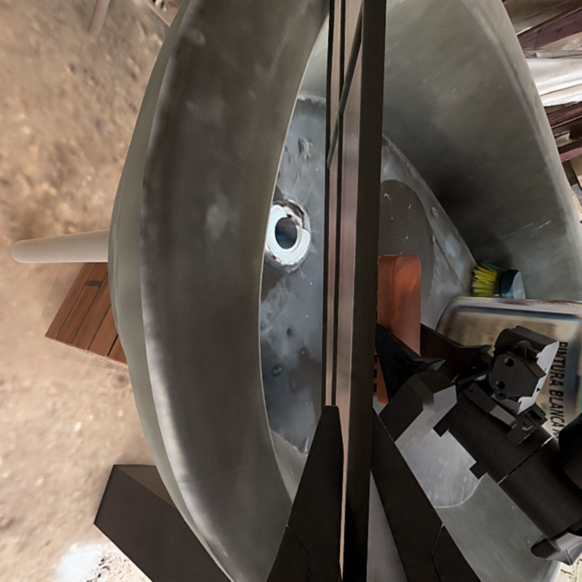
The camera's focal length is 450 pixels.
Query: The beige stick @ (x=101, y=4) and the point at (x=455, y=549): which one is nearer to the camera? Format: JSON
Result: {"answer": "point at (x=455, y=549)"}
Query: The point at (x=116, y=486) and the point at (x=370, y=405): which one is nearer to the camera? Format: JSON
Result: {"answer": "point at (x=370, y=405)"}
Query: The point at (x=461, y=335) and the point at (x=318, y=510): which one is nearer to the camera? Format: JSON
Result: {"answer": "point at (x=318, y=510)"}
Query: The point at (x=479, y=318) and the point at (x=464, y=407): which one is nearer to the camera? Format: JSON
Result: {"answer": "point at (x=464, y=407)"}
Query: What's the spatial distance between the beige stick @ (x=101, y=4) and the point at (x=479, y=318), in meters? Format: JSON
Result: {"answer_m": 0.93}
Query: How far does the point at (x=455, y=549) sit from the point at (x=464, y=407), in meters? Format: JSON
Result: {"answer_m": 0.29}
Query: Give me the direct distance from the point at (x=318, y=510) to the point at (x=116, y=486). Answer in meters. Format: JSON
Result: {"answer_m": 1.14}
